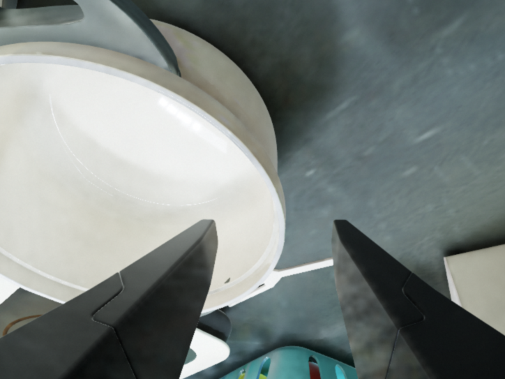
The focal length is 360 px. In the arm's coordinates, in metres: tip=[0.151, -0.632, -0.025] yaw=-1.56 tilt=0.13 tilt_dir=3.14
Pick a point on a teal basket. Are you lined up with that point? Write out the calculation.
Teal basket: pixel (285, 372)
Where the gripper would land: (276, 201)
Gap right in the image ≈ 0.001 m
Gap up in the image ≈ -0.199 m
Image right, in the arm's axes = (cos(yaw), sin(yaw)) = (cos(-1.56), sin(-1.56)) = (0.011, -1.000)
Image up, in the arm's axes = (-sin(yaw), cos(yaw)) = (1.000, 0.011)
Move = gap right * image right + gap up * image up = 0.001 * (0.011, -1.000) + (-0.199) * (1.000, 0.011) = (-0.199, -0.003) m
Goal = tip + move = (0.151, -0.632) + (-0.199, -0.003) = (-0.048, -0.635) m
Length of the move = sqrt((-0.199)^2 + (-0.003)^2) = 0.199 m
Lined up (within 0.02 m)? 0.199 >= 0.02, so no
